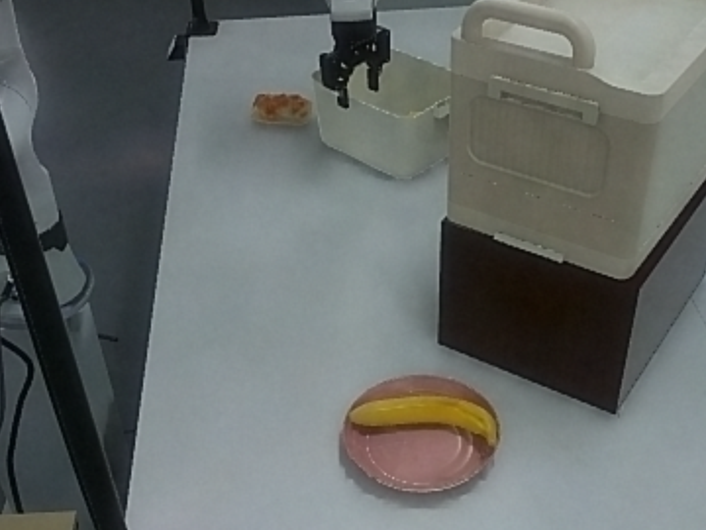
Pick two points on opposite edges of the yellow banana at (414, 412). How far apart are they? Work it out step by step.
Real size: about 16.9 cm
Endpoints: (363, 404), (495, 425)
Size in pixels = sqrt((495 - 363)^2 + (425 - 404)^2) = 134 px
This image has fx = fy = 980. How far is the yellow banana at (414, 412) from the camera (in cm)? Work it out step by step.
Depth = focal length * real size / size in pixels = 980 * 16.9 / 134 = 123.6 cm
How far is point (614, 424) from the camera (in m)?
1.261
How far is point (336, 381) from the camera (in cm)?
133.4
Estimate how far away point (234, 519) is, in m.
1.158
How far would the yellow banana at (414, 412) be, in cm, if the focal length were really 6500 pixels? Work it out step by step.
Depth = focal length * real size / size in pixels = 6500 * 16.9 / 134 = 819.8 cm
